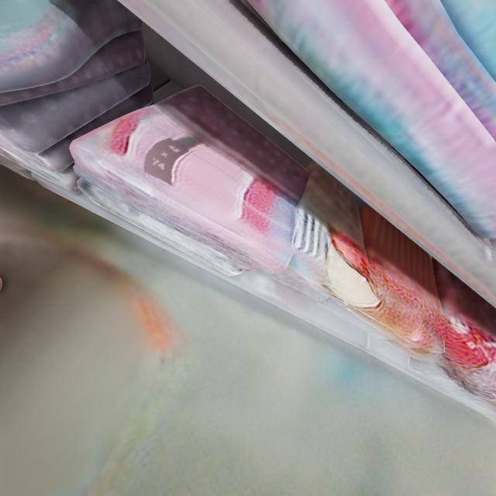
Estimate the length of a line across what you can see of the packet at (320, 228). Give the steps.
True span ≈ 32.1 cm
Edges: (307, 165), (335, 295)
Span in the image = √((335 − 307)² + (295 − 165)²) = 133 px
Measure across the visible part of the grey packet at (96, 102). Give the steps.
True span ≈ 22.7 cm
Edges: (2, 135), (148, 84)
Span in the image = √((148 − 2)² + (135 − 84)²) = 155 px
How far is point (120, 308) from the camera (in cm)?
38.2
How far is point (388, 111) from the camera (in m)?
0.12
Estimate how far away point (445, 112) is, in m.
0.11
